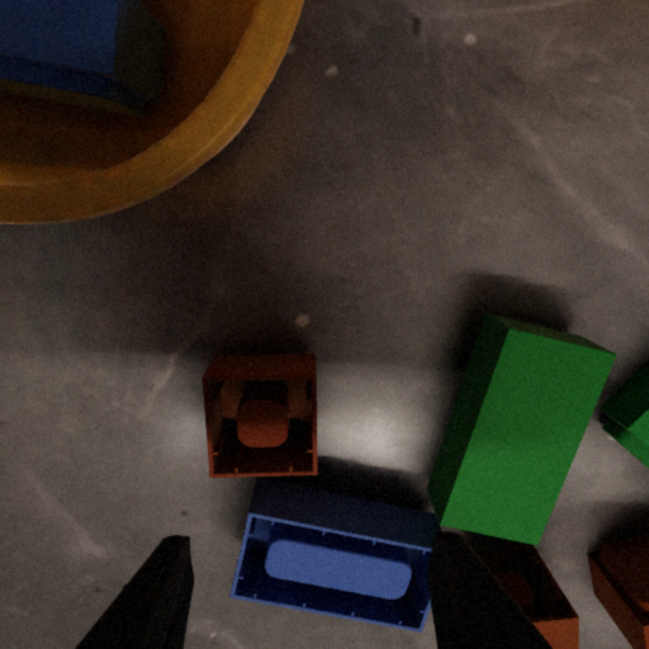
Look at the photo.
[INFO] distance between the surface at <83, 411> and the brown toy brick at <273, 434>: 7.0 cm
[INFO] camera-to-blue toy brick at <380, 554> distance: 15.2 cm
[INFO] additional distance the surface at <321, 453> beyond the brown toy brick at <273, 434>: 2.6 cm
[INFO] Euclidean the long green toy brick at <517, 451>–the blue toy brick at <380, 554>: 5.4 cm
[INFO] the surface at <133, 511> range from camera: 17.0 cm
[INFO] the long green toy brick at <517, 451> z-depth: 13.9 cm
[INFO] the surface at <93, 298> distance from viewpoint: 15.1 cm
